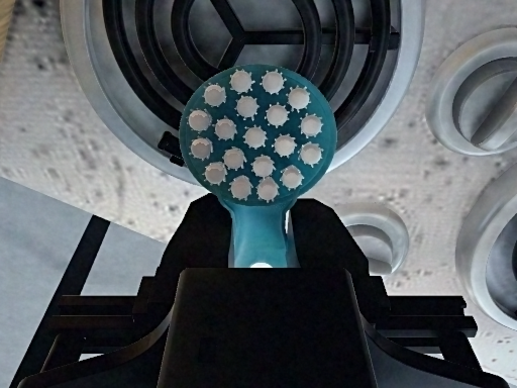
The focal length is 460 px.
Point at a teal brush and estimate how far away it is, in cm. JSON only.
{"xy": [223, 141], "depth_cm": 11.9}
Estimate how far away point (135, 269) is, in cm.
107.1
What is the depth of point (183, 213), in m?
0.226
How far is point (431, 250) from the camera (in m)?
0.240
